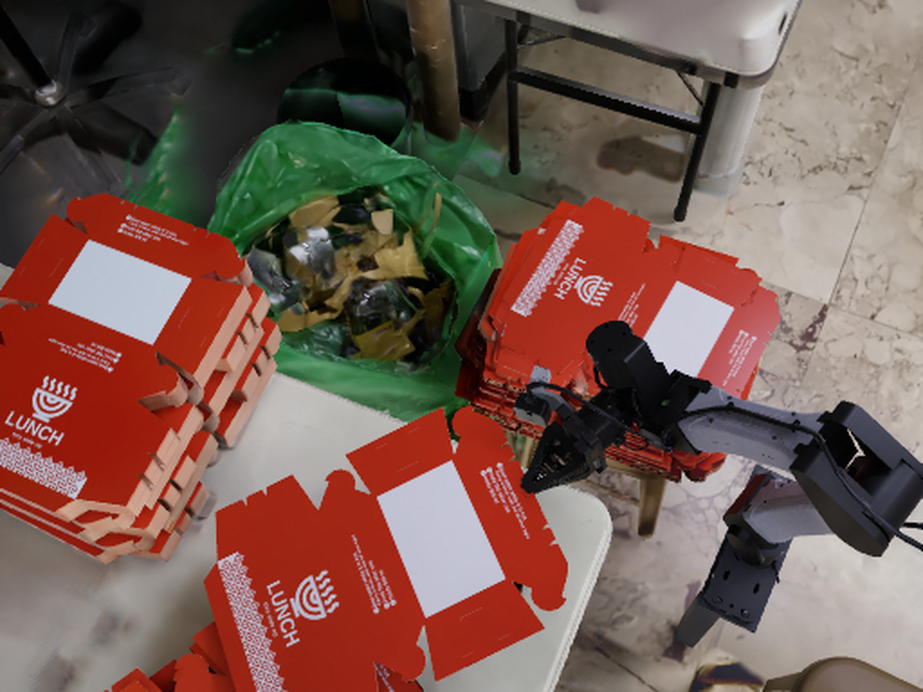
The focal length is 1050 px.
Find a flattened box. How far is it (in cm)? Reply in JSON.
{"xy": [327, 570], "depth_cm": 125.9}
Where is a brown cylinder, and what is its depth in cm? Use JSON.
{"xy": [444, 116], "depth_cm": 244.2}
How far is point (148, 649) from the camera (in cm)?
139.4
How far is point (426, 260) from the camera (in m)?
2.168
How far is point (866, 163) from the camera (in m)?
2.459
